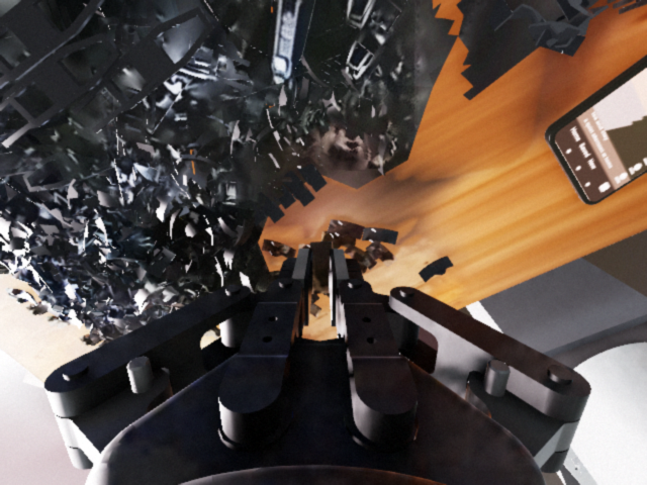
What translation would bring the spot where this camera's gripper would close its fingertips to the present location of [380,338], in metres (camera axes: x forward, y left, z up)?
(-0.077, -0.016, -0.010)

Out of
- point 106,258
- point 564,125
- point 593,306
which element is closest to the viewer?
point 564,125

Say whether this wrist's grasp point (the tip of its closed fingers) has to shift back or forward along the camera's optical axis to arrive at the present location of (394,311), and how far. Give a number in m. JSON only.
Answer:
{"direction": "back", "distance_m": 0.046}

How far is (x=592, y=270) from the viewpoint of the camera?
15.44 inches

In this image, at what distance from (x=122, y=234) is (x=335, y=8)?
220 mm

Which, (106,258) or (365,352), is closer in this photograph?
(365,352)

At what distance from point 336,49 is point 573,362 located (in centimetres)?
37.2

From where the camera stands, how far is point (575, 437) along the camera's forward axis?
30.5cm

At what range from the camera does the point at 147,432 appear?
2.42 inches

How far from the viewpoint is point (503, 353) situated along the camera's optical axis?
0.083 meters

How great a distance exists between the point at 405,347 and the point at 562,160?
22.9cm

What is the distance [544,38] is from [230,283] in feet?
0.989

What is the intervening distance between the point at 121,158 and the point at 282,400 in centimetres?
23.0

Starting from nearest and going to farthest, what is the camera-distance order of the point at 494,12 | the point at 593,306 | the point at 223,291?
the point at 223,291
the point at 494,12
the point at 593,306

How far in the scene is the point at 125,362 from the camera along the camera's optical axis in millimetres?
78

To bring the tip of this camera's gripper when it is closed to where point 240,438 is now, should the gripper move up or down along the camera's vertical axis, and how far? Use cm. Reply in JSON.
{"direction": "down", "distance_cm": 2.1}

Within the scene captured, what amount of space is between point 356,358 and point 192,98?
21.1 centimetres

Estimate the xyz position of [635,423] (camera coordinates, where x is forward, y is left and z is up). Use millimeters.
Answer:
(268, -264, -154)

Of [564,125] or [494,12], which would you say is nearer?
[494,12]

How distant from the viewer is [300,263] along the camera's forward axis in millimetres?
139

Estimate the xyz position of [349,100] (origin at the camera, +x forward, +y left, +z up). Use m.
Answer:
(0.230, -0.019, 0.103)

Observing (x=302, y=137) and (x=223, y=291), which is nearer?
(x=223, y=291)

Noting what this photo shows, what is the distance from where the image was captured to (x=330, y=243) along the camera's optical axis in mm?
156

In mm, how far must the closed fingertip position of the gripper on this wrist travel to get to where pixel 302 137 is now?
124

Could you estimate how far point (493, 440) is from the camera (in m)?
0.061

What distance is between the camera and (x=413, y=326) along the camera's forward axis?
0.363 feet

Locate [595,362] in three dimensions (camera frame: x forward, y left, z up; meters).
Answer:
(0.308, -0.265, -0.117)
